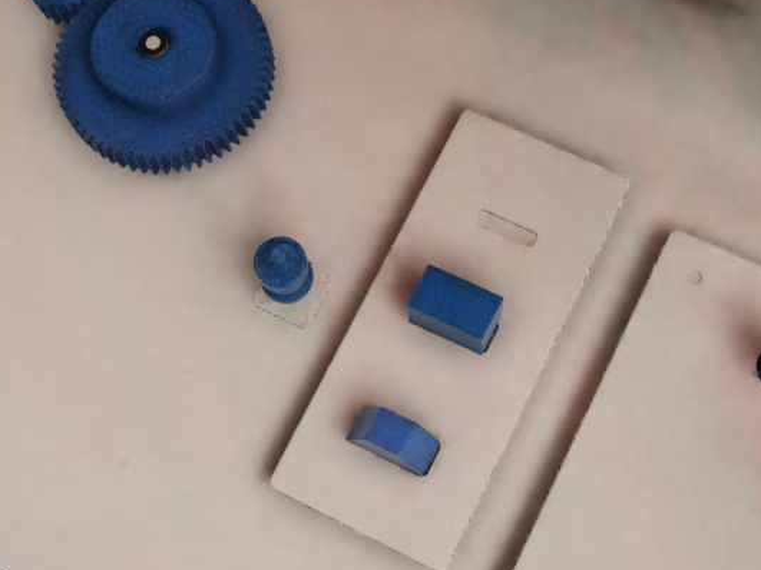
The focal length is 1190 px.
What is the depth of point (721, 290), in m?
0.313
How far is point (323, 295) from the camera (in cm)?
32.5
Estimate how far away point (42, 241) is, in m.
0.335
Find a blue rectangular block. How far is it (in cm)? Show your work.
Pixel: (467, 310)
Endpoints: (414, 290), (495, 327)
Size in pixels = √((495 - 414)² + (327 - 290)²) = 89 px
True size ≈ 2.4 cm
Depth = focal length × true size / size in pixels = 1190 × 2.4 / 89 = 32.1 cm
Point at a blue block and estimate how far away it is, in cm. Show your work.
Pixel: (394, 444)
Endpoints: (356, 419), (432, 457)
Size in pixels = √((432 - 356)² + (457 - 419)²) = 85 px
True size ≈ 2.1 cm
Depth = focal length × true size / size in pixels = 1190 × 2.1 / 85 = 29.4 cm
